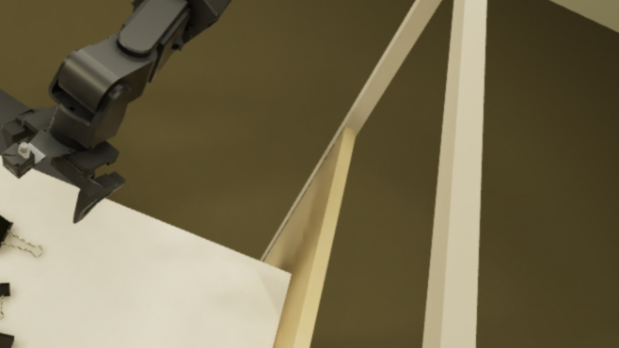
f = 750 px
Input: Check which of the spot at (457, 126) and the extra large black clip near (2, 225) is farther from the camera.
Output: extra large black clip near (2, 225)
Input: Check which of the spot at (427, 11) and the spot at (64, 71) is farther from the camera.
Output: spot at (427, 11)
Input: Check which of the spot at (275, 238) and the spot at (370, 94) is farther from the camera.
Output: spot at (275, 238)
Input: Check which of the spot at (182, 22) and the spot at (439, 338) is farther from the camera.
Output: spot at (182, 22)
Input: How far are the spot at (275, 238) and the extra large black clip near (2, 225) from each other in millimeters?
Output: 628
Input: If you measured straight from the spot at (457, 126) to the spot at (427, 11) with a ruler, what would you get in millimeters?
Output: 463
